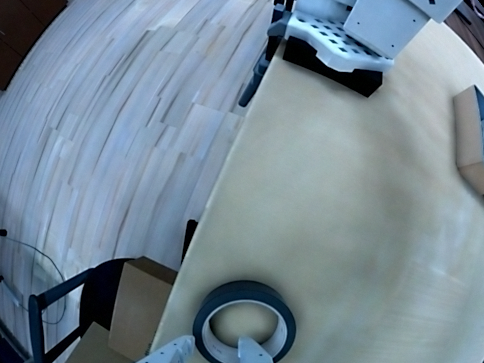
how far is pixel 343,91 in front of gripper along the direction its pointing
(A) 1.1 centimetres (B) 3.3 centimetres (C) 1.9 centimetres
(B) 3.3 centimetres
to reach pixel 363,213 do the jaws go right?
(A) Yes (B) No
(A) Yes
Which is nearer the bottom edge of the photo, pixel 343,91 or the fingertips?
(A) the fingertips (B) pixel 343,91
(A) the fingertips
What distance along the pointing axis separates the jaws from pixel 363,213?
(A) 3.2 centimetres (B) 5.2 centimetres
(A) 3.2 centimetres
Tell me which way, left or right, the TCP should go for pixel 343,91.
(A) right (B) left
(A) right
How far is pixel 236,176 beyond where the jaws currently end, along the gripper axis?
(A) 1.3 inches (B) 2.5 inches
(A) 1.3 inches
